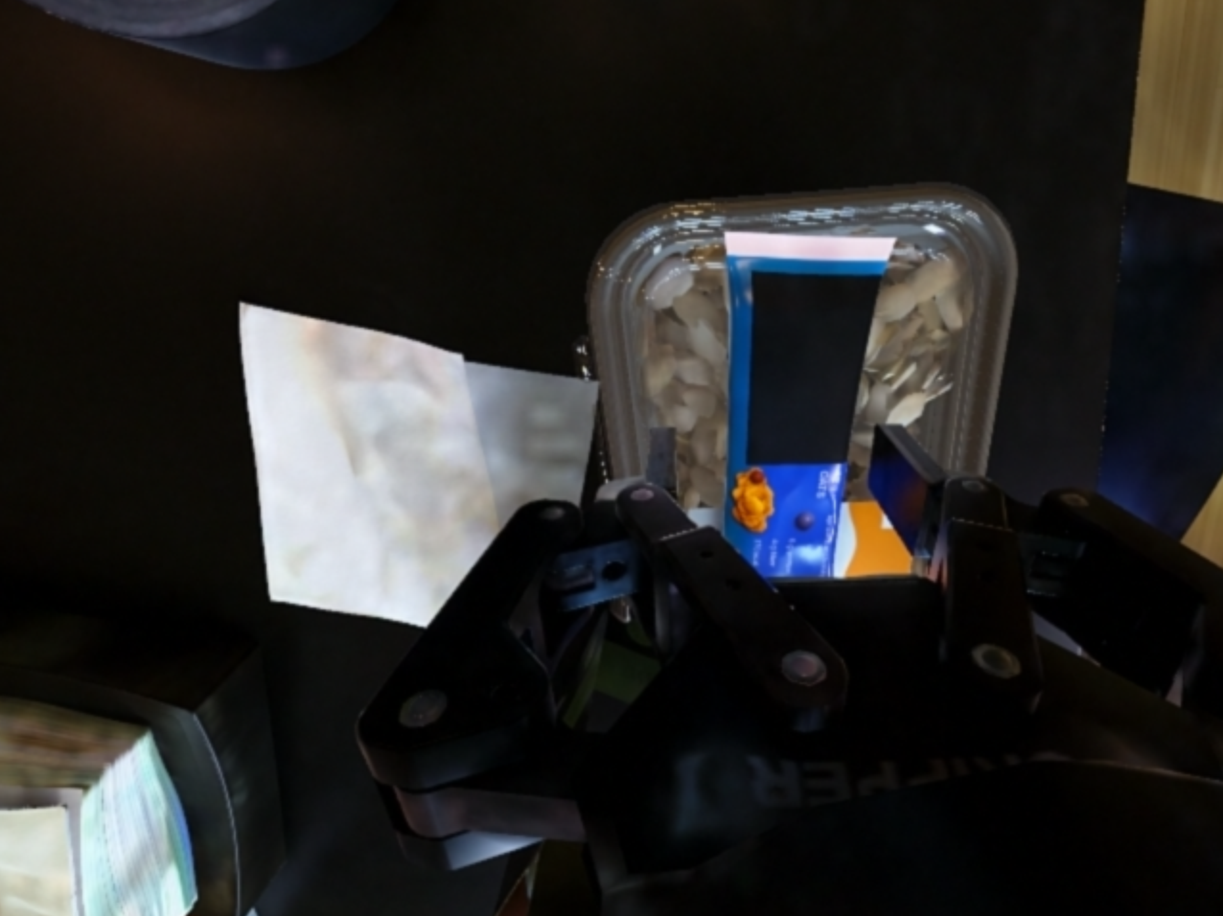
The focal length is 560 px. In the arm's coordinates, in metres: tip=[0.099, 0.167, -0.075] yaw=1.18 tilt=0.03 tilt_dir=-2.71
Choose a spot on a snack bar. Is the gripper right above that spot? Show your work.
Snack bar: pixel (792, 424)
Spot straight below the gripper: (764, 426)
Gap right in the picture ≈ 0.010 m
Gap up in the picture ≈ 0.000 m
Picture right, in the arm's axes = (cos(yaw), sin(yaw)) = (cos(1.18), sin(1.18)) = (0.381, 0.925)
Picture up, in the arm's axes = (-sin(yaw), cos(yaw)) = (-0.925, 0.381)
Move = gap right * picture right + gap up * picture up = 0.010 * (0.381, 0.925) + 0.000 * (-0.925, 0.381) = (0.004, 0.009) m
Target = tip + move = (0.099, 0.167) + (0.004, 0.009) = (0.103, 0.176) m
Distance to move = sqrt(0.004^2 + 0.009^2) = 0.010 m
Lined up (within 0.02 m)? 0.010 < 0.02, so yes
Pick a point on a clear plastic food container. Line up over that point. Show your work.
Clear plastic food container: pixel (579, 347)
Spot straight below the gripper: (764, 426)
Gap right in the picture ≈ -0.062 m
Gap up in the picture ≈ 0.023 m
Picture right, in the arm's axes = (cos(yaw), sin(yaw)) = (cos(1.18), sin(1.18)) = (0.381, 0.925)
Picture up, in the arm's axes = (-sin(yaw), cos(yaw)) = (-0.925, 0.381)
Move = gap right * picture right + gap up * picture up = -0.062 * (0.381, 0.925) + 0.023 * (-0.925, 0.381) = (-0.045, -0.049) m
Target = tip + move = (0.099, 0.167) + (-0.045, -0.049) = (0.054, 0.118) m
Distance to move = sqrt((-0.045)^2 + (-0.049)^2) = 0.067 m
Lined up already (within 0.02 m)? 0.067 >= 0.02, so no
